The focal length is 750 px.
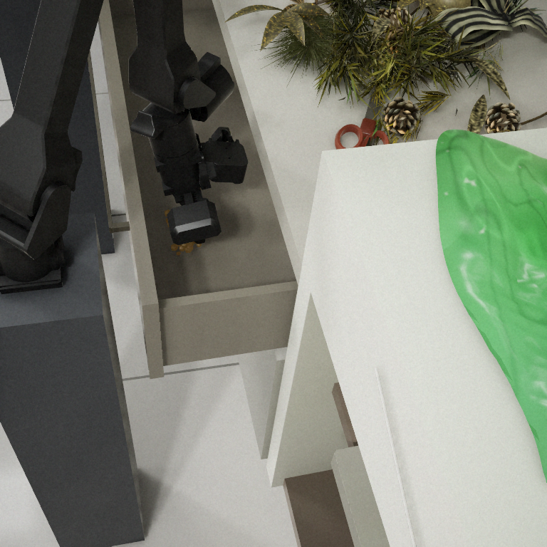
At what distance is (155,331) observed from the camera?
33.93 inches

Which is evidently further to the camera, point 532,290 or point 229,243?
point 229,243

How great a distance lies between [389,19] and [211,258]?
0.410 m

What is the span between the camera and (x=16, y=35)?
1222mm

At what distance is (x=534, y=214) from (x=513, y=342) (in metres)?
0.121

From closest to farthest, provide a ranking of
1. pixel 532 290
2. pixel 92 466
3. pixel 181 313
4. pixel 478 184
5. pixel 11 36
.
pixel 532 290 → pixel 478 184 → pixel 181 313 → pixel 92 466 → pixel 11 36

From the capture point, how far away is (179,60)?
805mm

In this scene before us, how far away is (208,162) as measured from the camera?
3.071ft

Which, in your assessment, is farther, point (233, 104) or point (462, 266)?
point (233, 104)

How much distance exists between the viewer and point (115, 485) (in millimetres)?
1108

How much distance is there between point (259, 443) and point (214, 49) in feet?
2.273

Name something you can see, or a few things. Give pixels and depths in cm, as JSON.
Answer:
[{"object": "thin white rod", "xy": [379, 384], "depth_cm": 58.8}, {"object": "gold leaf pine sprig", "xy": [313, 33], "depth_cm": 101.8}, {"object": "scissors", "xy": [365, 129], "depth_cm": 94.1}]

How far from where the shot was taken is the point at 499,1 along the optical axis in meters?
1.067

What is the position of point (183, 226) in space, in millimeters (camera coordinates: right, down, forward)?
(-110, -57, 912)

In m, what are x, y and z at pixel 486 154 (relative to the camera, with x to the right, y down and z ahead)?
(0.193, -0.107, 0.675)

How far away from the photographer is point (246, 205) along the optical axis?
111.5 centimetres

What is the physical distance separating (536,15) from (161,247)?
2.083 ft

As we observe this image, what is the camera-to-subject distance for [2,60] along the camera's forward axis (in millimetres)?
1255
